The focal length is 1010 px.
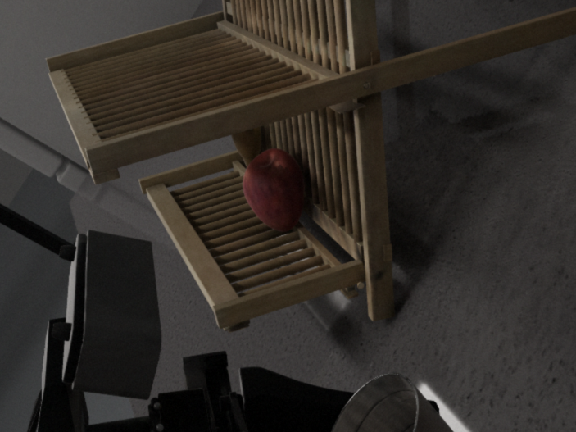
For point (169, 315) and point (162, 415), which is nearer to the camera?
point (162, 415)

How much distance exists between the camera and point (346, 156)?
2.589 feet

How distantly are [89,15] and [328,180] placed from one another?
111.2cm

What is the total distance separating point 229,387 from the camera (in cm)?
40.1

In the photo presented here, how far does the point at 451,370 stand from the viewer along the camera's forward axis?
700 millimetres

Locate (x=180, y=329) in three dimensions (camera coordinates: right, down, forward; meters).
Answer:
(-0.121, 0.128, 1.134)

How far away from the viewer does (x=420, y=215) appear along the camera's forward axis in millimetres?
840

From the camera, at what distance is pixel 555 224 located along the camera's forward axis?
2.263 feet

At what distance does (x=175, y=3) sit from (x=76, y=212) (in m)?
0.427

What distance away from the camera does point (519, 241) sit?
0.712 metres

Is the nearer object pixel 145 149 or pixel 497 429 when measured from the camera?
pixel 497 429

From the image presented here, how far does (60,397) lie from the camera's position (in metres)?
0.292

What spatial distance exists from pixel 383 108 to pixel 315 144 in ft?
0.576

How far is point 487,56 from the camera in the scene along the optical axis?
739 mm

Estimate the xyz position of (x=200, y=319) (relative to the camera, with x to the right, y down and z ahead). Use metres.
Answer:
(-0.096, 0.113, 1.104)

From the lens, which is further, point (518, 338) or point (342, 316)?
point (342, 316)
